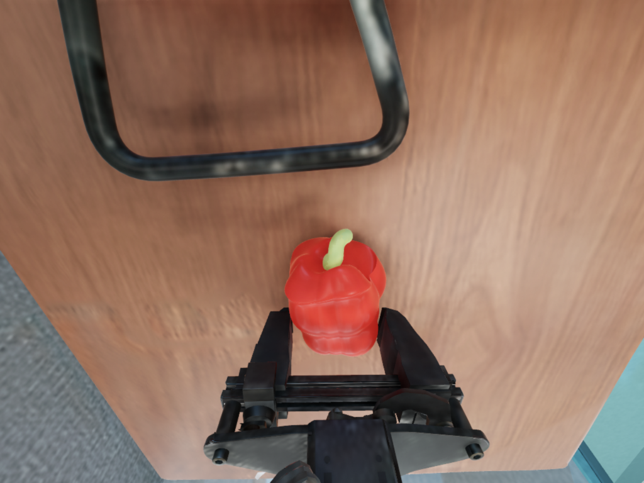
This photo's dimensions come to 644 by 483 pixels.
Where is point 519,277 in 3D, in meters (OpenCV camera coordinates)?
(0.118, 0.022, 0.158)

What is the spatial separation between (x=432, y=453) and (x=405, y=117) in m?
0.117

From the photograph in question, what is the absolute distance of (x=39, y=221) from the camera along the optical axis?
0.144m

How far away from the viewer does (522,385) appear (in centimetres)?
20.2

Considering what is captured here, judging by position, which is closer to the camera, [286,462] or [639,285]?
[286,462]

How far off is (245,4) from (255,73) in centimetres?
2.3

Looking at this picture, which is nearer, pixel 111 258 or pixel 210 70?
pixel 210 70

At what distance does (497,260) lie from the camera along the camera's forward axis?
15.3 centimetres

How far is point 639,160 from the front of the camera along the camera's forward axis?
12.8cm

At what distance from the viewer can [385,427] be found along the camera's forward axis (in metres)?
0.091

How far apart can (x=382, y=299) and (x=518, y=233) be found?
0.083 m

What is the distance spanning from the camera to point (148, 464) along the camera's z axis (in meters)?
0.258

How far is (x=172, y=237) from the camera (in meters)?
0.148

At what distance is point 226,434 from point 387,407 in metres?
0.059

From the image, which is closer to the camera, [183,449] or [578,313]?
[578,313]

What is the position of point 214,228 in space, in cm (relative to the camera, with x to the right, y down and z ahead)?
(-5.9, -0.7, 14.5)

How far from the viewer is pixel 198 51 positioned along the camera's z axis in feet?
0.360

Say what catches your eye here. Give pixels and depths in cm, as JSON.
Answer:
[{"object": "red pepper", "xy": [339, 286], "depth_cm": 10.6}]
